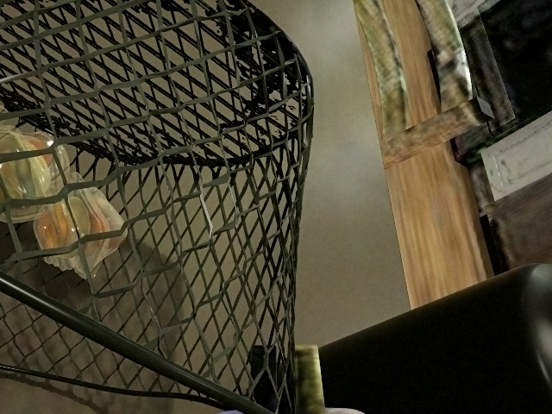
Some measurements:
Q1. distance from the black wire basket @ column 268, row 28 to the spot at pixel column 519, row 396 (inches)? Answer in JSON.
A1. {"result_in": 6.3}

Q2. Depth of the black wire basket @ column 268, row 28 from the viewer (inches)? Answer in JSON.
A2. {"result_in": 6.7}

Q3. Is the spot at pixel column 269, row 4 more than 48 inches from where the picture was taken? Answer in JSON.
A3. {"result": false}

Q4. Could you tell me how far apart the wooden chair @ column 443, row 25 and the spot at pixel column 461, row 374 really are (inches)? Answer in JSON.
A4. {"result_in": 29.8}

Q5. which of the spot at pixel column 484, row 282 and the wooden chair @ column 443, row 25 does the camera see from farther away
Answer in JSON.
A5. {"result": "wooden chair @ column 443, row 25"}

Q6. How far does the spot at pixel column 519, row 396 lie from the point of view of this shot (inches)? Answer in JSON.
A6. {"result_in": 8.3}

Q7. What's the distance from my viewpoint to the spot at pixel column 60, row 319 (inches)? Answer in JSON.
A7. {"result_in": 3.4}

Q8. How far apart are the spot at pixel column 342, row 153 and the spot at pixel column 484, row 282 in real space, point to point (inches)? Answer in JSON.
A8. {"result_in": 11.9}

